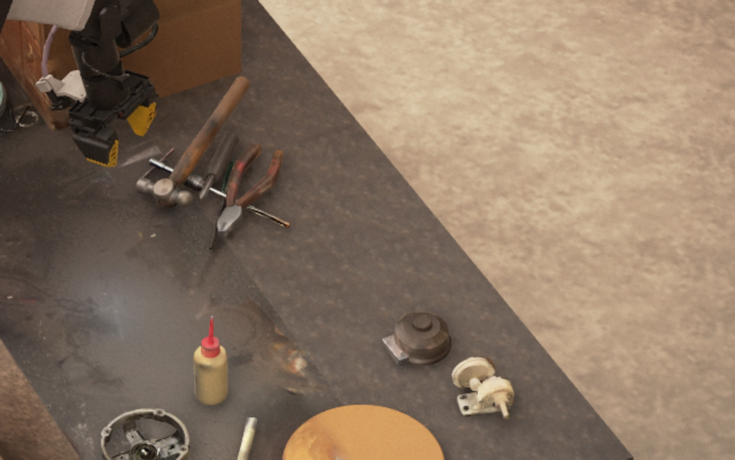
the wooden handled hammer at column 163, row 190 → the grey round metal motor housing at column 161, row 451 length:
0.5 meters
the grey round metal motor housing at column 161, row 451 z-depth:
3.0 meters
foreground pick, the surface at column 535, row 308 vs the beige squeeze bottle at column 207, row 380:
the beige squeeze bottle at column 207, row 380
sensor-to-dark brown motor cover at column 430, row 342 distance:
3.1 meters
